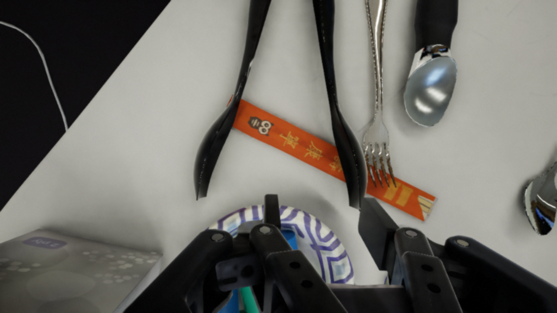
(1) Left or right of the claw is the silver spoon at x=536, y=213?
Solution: Right
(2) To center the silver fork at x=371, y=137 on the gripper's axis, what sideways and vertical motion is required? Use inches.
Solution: Right 2.9 in, up 0.4 in
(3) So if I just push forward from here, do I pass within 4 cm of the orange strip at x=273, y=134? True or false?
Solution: True
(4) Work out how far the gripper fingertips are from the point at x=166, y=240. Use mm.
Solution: 179 mm
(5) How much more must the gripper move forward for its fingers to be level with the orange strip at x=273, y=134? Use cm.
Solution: 12.3 cm
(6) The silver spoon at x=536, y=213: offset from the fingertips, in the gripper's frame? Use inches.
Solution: Right 9.4 in, down 2.5 in, forward 4.1 in
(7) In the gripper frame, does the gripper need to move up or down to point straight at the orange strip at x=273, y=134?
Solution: Up
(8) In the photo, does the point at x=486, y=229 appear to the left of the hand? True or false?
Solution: False
